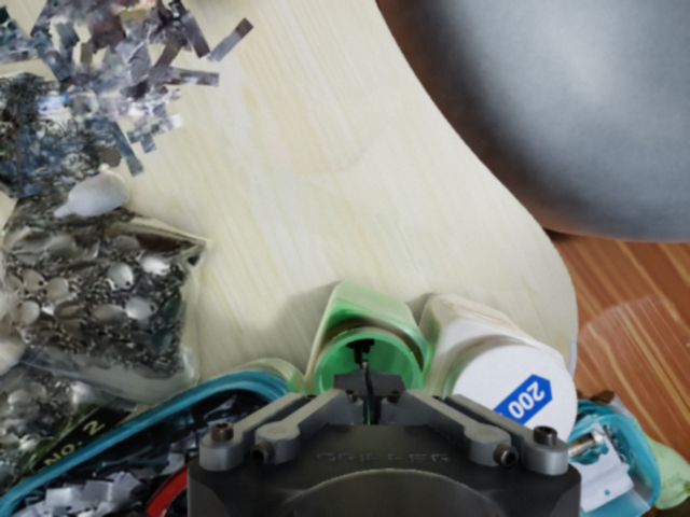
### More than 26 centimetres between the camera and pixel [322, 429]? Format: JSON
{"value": false}

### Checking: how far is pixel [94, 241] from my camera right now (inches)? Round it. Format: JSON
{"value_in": 12}

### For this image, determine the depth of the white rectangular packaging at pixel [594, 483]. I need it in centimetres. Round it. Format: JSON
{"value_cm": 51}

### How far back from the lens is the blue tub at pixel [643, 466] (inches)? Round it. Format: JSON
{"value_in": 20}

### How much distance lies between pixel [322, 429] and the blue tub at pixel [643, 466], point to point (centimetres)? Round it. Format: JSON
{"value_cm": 53}

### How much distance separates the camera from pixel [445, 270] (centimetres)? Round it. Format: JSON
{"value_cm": 31}

